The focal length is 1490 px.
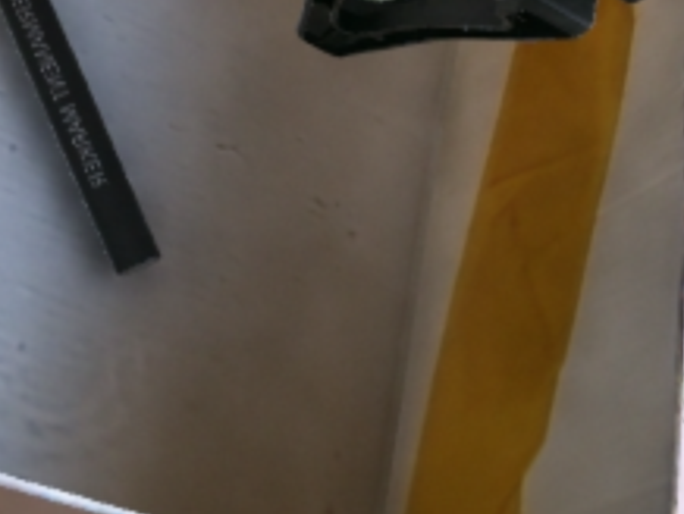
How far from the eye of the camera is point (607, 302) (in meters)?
0.38

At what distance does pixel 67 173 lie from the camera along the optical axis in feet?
1.36

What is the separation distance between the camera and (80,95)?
40.8 centimetres

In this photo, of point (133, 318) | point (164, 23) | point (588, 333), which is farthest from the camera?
point (164, 23)

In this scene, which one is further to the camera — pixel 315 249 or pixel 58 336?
pixel 315 249

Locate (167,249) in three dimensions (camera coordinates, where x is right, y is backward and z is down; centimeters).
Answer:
(-4.9, -42.5, -0.2)

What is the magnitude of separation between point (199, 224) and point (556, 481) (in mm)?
133

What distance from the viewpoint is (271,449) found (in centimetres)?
42.1

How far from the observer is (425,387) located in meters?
0.44

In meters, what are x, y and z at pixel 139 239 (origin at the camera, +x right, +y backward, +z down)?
(-0.054, -0.404, -0.005)

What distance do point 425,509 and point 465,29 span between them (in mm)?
143

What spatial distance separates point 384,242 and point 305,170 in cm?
3.4

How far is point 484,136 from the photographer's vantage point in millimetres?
469

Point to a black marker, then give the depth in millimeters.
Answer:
(114, 230), 404 millimeters

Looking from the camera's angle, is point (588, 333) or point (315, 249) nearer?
point (588, 333)

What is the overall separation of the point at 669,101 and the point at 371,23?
3.39 inches

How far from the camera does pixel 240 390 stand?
42.3 cm

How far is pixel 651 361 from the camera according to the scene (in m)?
0.35
